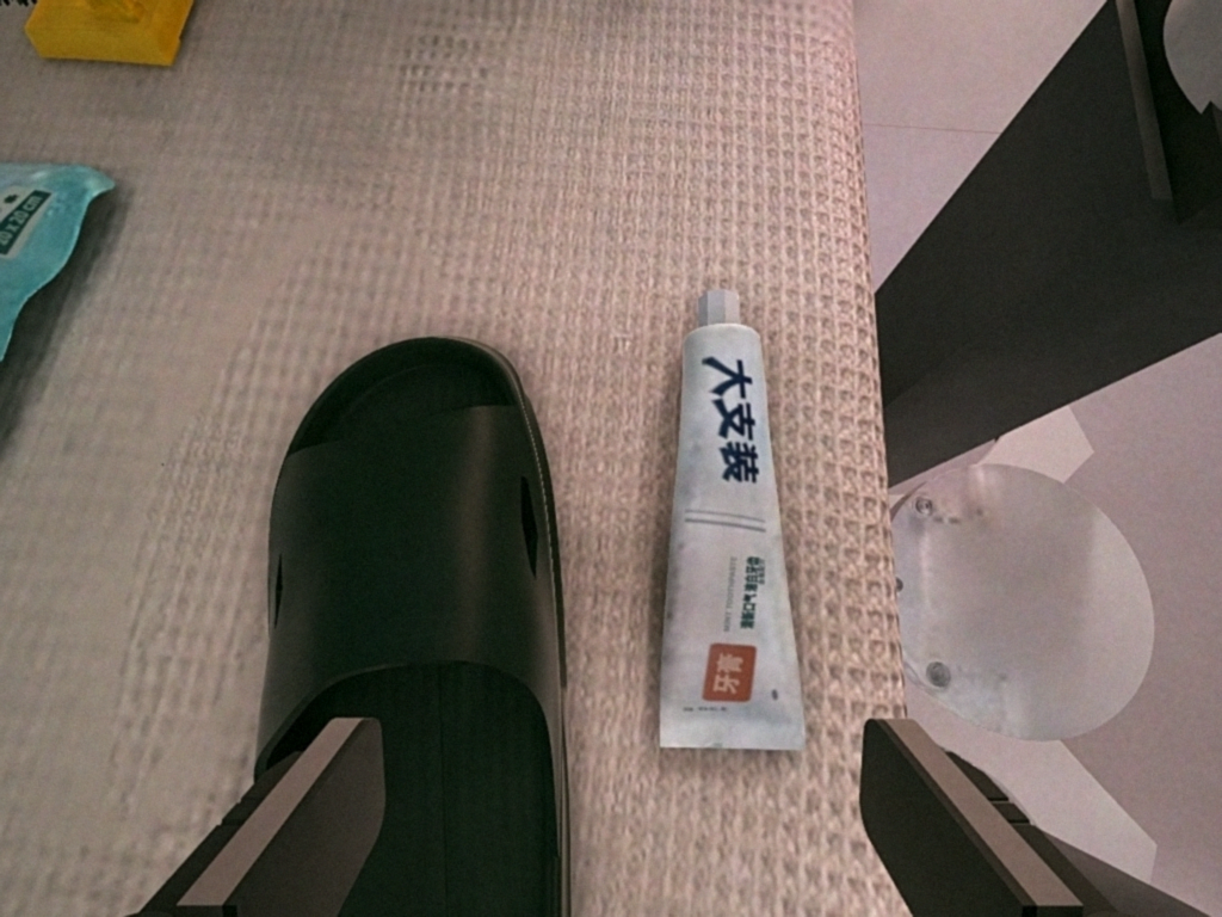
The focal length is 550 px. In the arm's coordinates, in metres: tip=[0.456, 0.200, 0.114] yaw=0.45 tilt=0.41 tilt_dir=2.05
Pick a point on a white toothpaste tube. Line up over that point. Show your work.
White toothpaste tube: at (704, 646)
Spot straight below the gripper: (620, 678)
Offset right in the image ≈ 0.031 m
Offset up in the image ≈ 0.012 m
Image right, in the arm's axes = (cos(yaw), sin(yaw)) = (cos(0.45), sin(0.45)) = (0.900, 0.435)
Image up, in the arm's axes = (-sin(yaw), cos(yaw)) = (-0.435, 0.900)
Move = offset right · image right + offset up · image up = 0.031 · (0.900, 0.435) + 0.012 · (-0.435, 0.900) = (0.023, 0.024) m
Target = tip + move = (0.456, 0.200) + (0.023, 0.024) = (0.479, 0.224) m
Distance to move = √(0.023² + 0.024²) = 0.033 m
Lined up already (within 0.02 m)? 0.033 ≥ 0.02, so no
